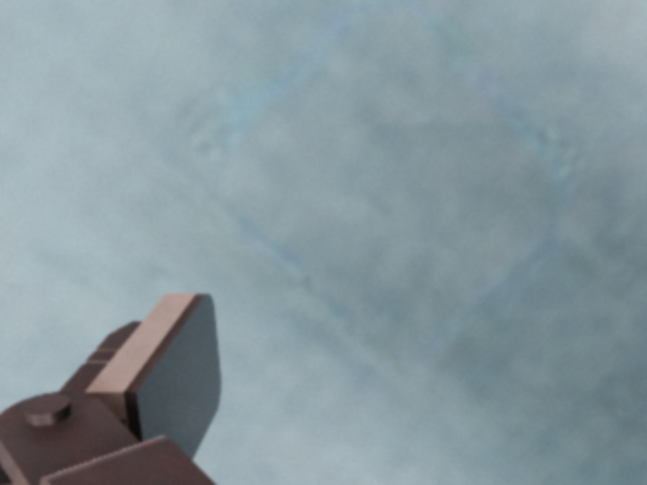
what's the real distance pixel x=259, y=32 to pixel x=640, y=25 0.106m
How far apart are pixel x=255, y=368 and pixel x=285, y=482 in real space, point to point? 0.045m
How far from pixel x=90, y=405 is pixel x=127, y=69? 0.162m
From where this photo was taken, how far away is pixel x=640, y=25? 0.231m
